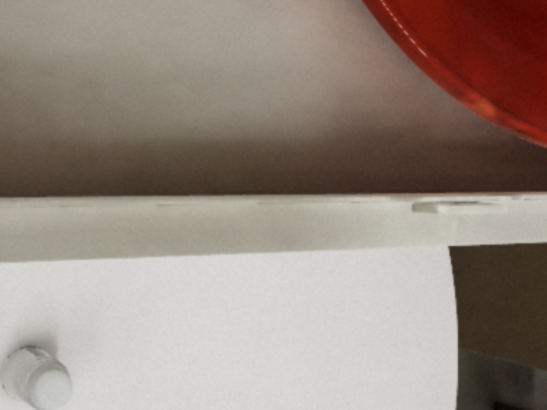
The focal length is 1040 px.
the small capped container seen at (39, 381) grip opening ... 40 millimeters
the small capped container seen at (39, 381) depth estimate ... 755 millimeters
